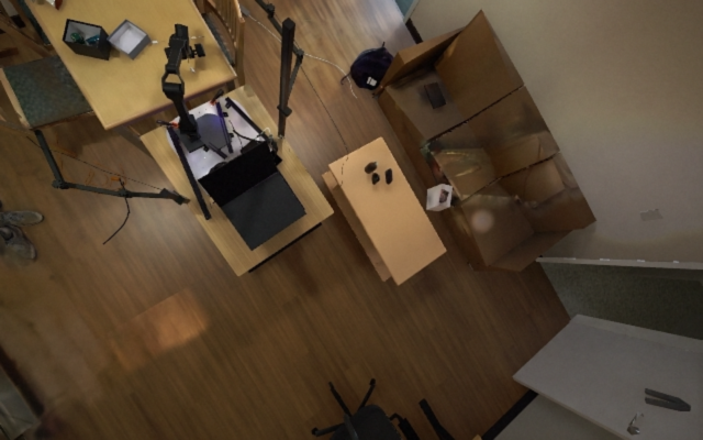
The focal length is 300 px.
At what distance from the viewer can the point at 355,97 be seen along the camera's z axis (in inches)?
111.07

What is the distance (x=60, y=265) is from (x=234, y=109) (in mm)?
1700

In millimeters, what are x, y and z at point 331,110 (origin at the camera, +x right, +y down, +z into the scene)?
(-186, -998, 2747)

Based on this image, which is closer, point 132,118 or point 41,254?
point 132,118

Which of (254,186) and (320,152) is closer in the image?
(254,186)

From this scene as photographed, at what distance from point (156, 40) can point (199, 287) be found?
5.467 ft

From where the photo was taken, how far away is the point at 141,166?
230.8cm

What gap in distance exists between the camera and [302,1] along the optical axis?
277.5 centimetres

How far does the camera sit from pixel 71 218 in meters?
2.163

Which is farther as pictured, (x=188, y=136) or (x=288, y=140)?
(x=288, y=140)

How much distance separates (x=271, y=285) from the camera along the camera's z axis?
97.35 inches

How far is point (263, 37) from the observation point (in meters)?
2.647

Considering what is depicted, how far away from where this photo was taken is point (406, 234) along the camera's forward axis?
92.37 inches

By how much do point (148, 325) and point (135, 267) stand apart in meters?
0.434

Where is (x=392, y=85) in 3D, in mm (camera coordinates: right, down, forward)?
(350, -1144, 2557)

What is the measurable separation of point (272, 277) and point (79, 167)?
5.311 ft

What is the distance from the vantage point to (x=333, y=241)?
2.639 metres
